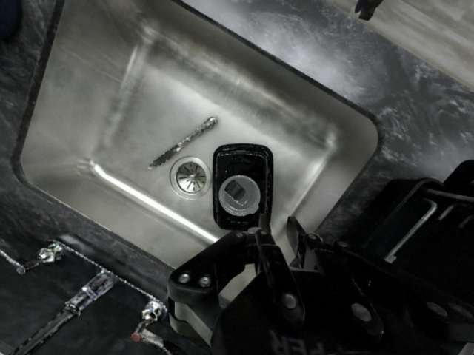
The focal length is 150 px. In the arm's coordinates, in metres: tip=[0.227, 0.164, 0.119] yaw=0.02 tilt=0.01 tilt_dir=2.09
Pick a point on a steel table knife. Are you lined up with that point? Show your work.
Steel table knife: at (158, 162)
Going straight down, the gripper lands at: (262, 187)
Offset right in the image ~ -0.268 m
Offset up in the image ~ 0.036 m
Image right, in the arm's axes = (cos(yaw), sin(yaw)) = (cos(0.02), sin(0.02)) = (1.000, 0.020)
Image up, in the arm's axes = (-sin(yaw), cos(yaw)) = (-0.020, 1.000)
Move = offset right * image right + offset up * image up = -0.268 * (1.000, 0.020) + 0.036 * (-0.020, 1.000) = (-0.269, 0.031) m
Target = tip + move = (0.227, 0.164) + (-0.269, 0.031) = (-0.042, 0.195) m
Length of the move = sqrt((-0.269)**2 + 0.031**2) = 0.271 m
Lined up (within 0.02 m)? 0.271 >= 0.02, so no
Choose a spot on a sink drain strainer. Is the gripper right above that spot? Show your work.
Sink drain strainer: at (189, 180)
Going straight down, the gripper lands at: (262, 187)
Offset right in the image ~ -0.197 m
Offset up in the image ~ -0.011 m (measured in the arm's xy plane; from this camera angle, the point appears above the landing spot)
Image right, in the arm's axes = (cos(yaw), sin(yaw)) = (cos(0.02), sin(0.02)) = (1.000, 0.020)
Image up, in the arm's axes = (-sin(yaw), cos(yaw)) = (-0.020, 1.000)
Move = offset right * image right + offset up * image up = -0.197 * (1.000, 0.020) + (-0.011) * (-0.020, 1.000) = (-0.197, -0.015) m
Target = tip + move = (0.227, 0.164) + (-0.197, -0.015) = (0.030, 0.149) m
Length of the move = sqrt((-0.197)**2 + (-0.015)**2) = 0.198 m
Lined up (within 0.02 m)? 0.198 >= 0.02, so no
